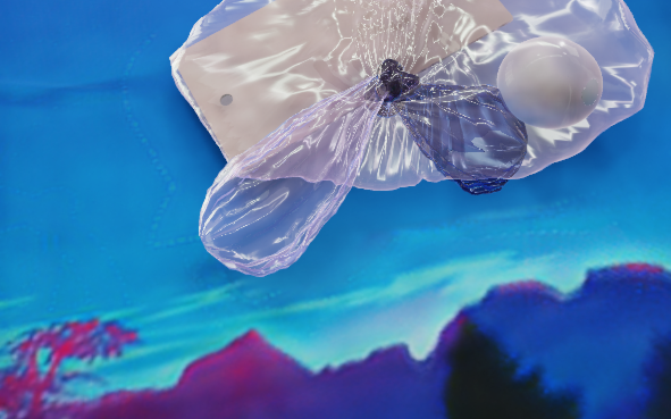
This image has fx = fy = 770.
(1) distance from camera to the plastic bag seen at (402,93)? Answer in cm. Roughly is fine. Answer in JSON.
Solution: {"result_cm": 44}
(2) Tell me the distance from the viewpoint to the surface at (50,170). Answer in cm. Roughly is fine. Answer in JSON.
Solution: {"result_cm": 48}
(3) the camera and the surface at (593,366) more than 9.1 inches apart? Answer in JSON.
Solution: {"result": true}
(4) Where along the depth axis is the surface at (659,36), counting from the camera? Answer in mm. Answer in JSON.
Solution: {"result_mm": 505}
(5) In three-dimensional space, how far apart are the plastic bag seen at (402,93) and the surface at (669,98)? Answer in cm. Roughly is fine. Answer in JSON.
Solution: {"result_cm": 18}
